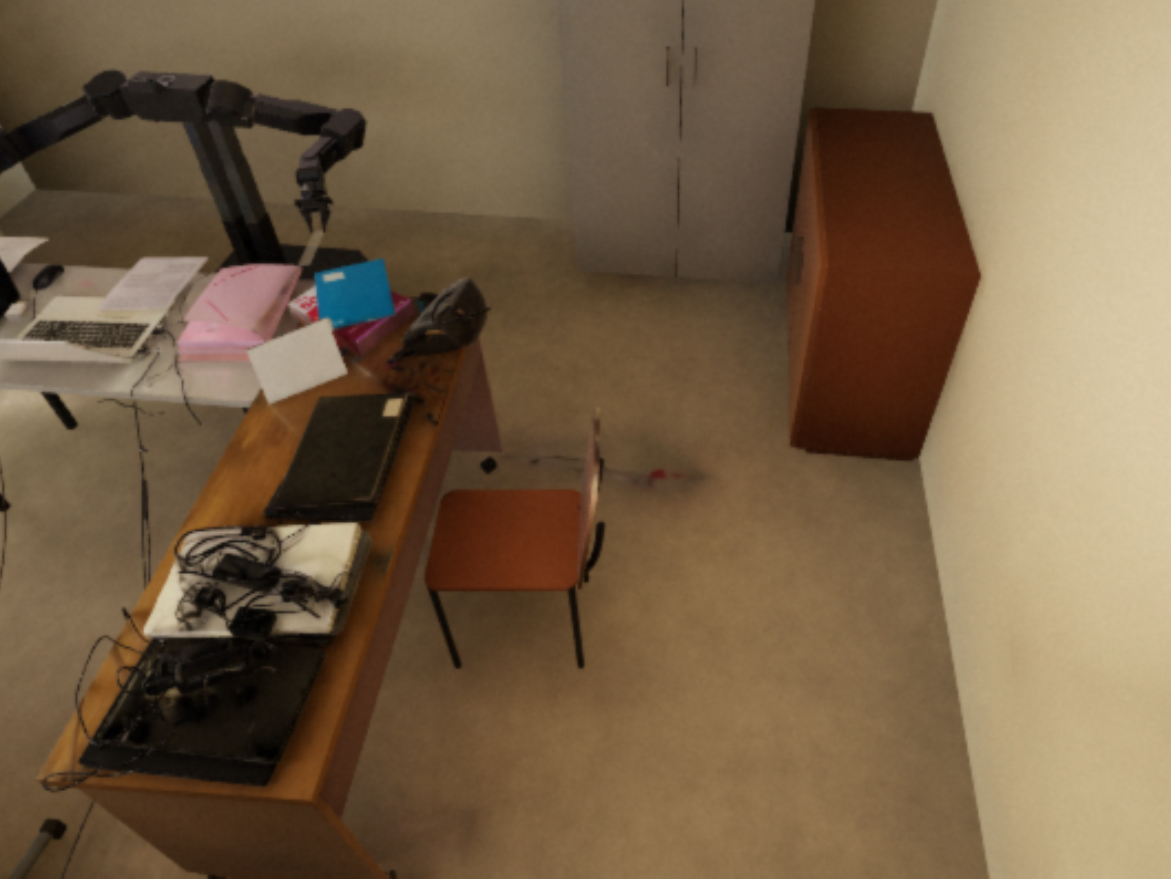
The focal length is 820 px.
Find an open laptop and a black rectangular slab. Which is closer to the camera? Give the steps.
Open laptop: at (71, 328), depth ≈ 237.7 cm
Black rectangular slab: at (202, 764), depth ≈ 145.8 cm
Compare the depths: 145.8 < 237.7
Answer: black rectangular slab
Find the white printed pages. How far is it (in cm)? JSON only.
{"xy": [158, 280], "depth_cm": 255.3}
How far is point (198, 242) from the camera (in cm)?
398.5
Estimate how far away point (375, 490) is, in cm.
185.9
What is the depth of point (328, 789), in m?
1.523
